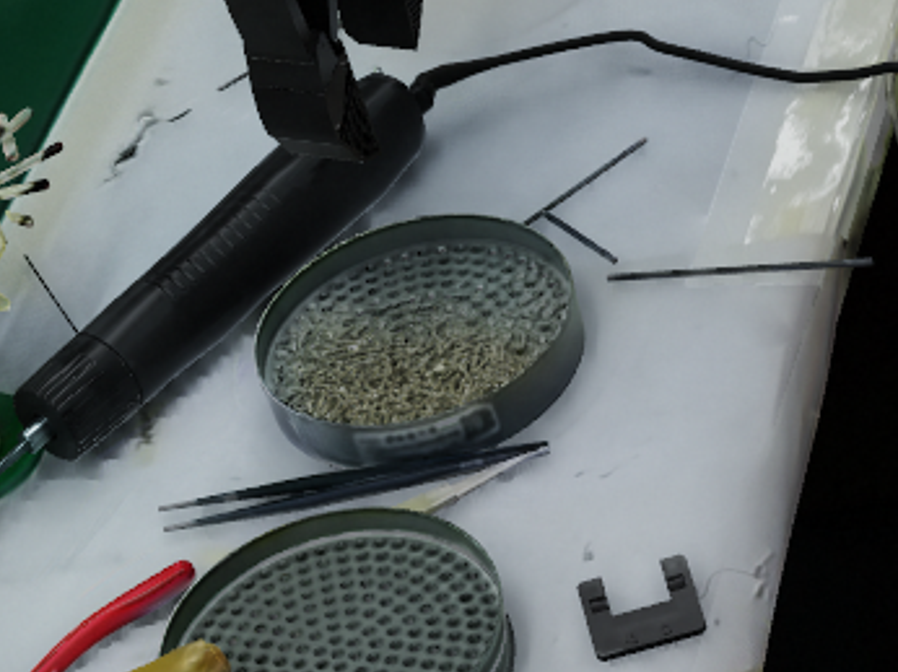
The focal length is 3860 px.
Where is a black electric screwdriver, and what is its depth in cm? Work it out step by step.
Pixel: (164, 297)
Opposite edges: (141, 275), (207, 350)
Size in the image = √((207 − 141)² + (350 − 275)²) = 100 px
True size ≈ 3.6 cm
Distance from the camera = focal length × true size ÷ size in the image = 3860 × 3.6 ÷ 100 = 139.0 cm
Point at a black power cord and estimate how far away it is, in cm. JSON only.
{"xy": [434, 81], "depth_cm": 146.1}
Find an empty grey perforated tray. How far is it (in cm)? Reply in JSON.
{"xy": [408, 649], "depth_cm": 124.1}
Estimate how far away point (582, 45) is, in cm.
146.7
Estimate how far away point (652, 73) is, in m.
1.46
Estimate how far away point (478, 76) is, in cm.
149.7
